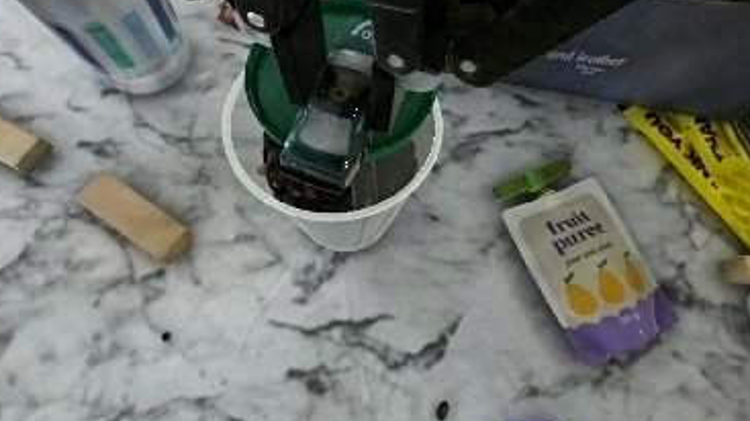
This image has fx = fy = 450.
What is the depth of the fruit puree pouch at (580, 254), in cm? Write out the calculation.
Physical size ≈ 11.1 cm
Edges: (543, 189), (634, 347)
Apparent size = sqrt((634 - 543)^2 + (347 - 189)^2) = 182 px
Distance from the camera = focal length * physical size / apparent size = 450 * 11.1 / 182 = 27.4 cm
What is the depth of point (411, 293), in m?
0.297
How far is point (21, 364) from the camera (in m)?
0.270
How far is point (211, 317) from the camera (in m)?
0.285
